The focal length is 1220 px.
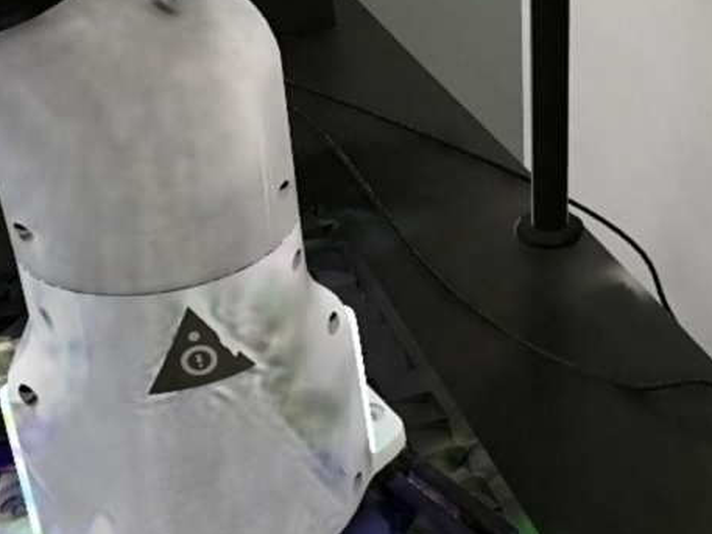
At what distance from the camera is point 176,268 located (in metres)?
0.451

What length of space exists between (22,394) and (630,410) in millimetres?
317

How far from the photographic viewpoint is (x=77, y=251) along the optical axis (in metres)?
0.449

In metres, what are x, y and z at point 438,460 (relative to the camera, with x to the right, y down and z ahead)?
(0.043, 0.099, 0.626)

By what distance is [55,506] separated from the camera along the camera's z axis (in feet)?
1.707

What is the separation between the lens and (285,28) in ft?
3.876

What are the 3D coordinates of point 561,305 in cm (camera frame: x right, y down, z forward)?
(12.7, 2.4, 74.5)

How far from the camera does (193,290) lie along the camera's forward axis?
45.8 centimetres

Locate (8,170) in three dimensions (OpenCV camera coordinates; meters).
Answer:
(-0.120, -0.034, 0.445)

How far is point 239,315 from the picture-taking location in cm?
47.2

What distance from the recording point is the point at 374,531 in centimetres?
58.2

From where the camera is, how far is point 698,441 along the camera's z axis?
2.053 feet

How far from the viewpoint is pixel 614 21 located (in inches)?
78.36

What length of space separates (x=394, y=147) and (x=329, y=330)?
450 millimetres

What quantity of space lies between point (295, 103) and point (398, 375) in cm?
42.2

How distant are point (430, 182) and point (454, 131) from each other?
0.298 ft

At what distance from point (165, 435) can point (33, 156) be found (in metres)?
0.121

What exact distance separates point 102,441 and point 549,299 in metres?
0.342
